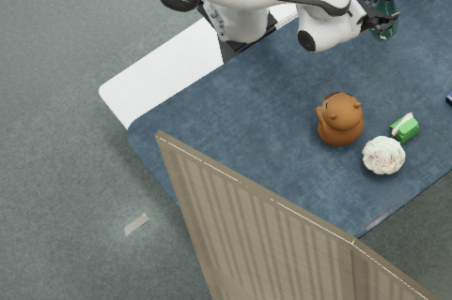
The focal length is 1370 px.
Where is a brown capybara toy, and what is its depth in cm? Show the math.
Location: (331, 114)
Edge pixels: (335, 91), (343, 145)
Span in the image = √((343 − 335)² + (145 − 91)²) = 55 px
Real span ≈ 16.5 cm
Distance = focal length × real span ÷ span in the image = 1370 × 16.5 ÷ 55 = 411.0 cm
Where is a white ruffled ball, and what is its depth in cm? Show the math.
Location: (376, 156)
Edge pixels: (363, 155), (404, 155)
Span in the image = 404 − 363 = 41 px
Real span ≈ 12.1 cm
Distance = focal length × real span ÷ span in the image = 1370 × 12.1 ÷ 41 = 404.3 cm
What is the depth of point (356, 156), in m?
4.093
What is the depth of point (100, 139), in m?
4.974
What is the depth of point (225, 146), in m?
4.121
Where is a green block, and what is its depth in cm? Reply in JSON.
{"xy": [410, 127], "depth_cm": 406.7}
